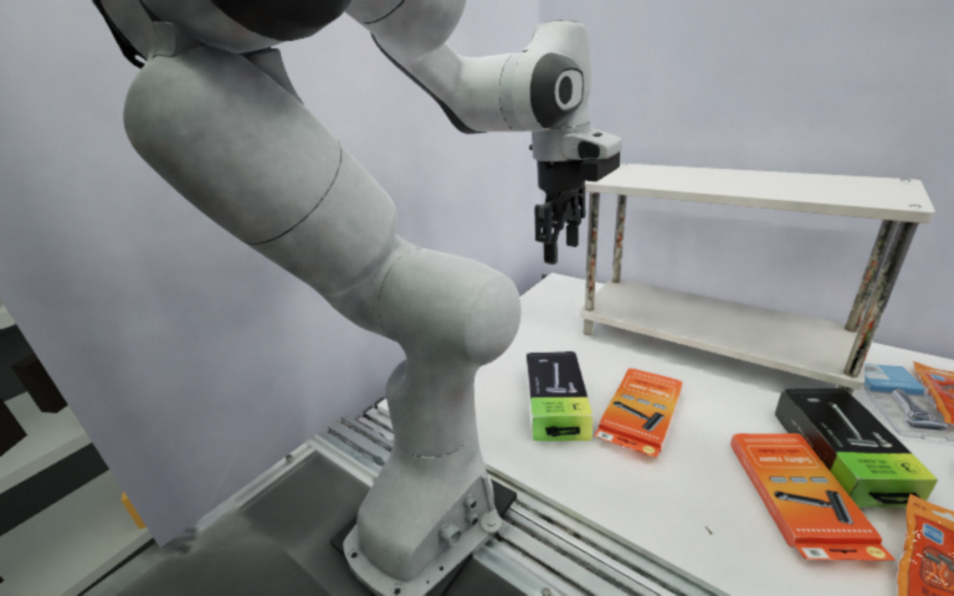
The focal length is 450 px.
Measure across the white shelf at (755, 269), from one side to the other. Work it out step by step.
Actual size ≈ 35.0 cm
Opposite edges: (751, 362), (761, 171)
Size in pixels = √((761 - 751)² + (362 - 171)²) = 191 px
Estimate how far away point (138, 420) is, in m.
0.566
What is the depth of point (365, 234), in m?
0.358
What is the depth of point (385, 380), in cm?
92.0
